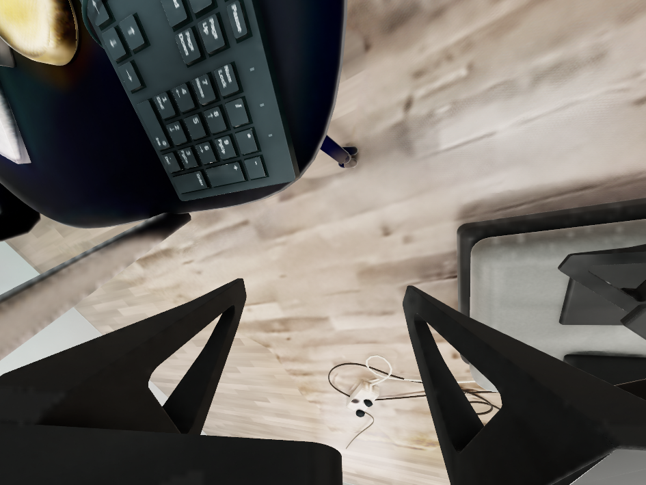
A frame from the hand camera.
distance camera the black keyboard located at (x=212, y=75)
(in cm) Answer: 14.2 cm
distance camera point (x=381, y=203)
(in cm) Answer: 61.8 cm
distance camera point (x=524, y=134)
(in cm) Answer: 47.0 cm
